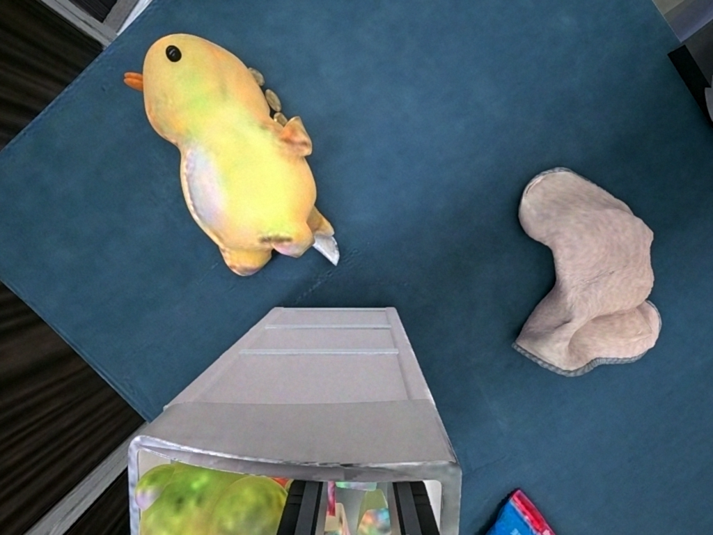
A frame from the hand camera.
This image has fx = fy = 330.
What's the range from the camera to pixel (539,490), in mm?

394 millimeters.

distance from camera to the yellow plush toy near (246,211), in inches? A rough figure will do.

11 inches.

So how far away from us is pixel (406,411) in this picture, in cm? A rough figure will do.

16 centimeters.

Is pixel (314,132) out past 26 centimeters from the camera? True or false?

True.

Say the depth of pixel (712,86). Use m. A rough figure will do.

0.32 meters.

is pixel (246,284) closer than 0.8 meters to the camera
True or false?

True.

